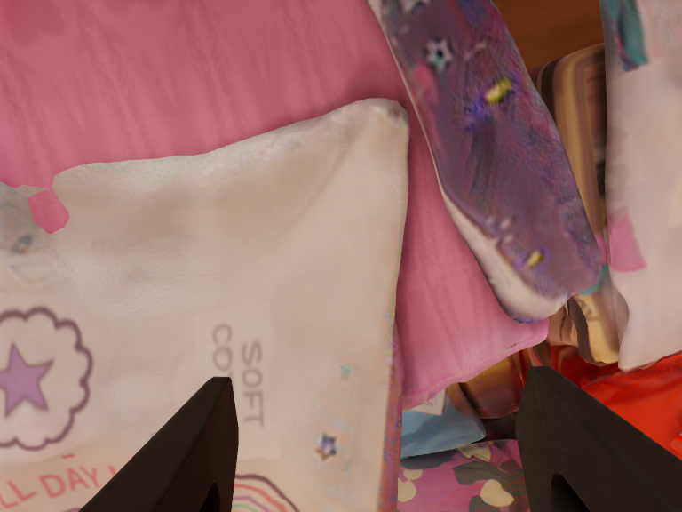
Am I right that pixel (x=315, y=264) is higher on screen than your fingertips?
Yes.

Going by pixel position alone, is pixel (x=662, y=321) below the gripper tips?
No.

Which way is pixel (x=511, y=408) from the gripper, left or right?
My answer: right.

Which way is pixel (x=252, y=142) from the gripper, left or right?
My answer: left.

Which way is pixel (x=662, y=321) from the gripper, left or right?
My answer: right.

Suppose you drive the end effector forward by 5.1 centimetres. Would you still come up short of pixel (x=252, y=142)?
Yes.

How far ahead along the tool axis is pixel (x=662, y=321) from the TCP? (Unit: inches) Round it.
About 6 inches, forward only.

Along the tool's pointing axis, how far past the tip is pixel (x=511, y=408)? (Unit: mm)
About 235 millimetres.

